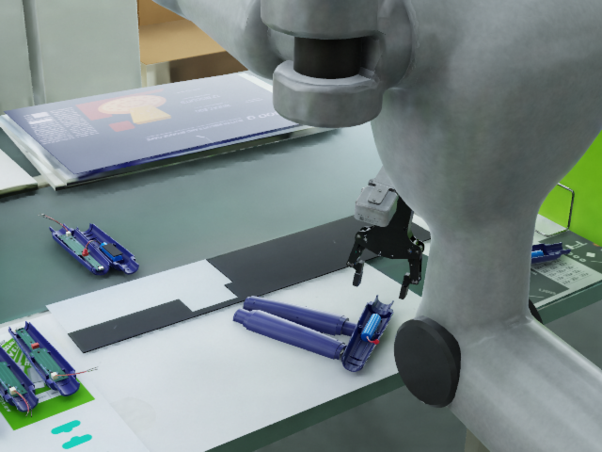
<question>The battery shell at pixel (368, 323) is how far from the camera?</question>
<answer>1.26m</answer>
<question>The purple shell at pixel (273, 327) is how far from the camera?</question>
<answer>1.25m</answer>
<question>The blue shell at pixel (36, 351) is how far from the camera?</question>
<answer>1.19m</answer>
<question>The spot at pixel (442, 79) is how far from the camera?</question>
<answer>0.83m</answer>
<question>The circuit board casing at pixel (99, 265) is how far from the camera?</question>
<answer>1.41m</answer>
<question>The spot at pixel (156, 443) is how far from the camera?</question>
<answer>1.06m</answer>
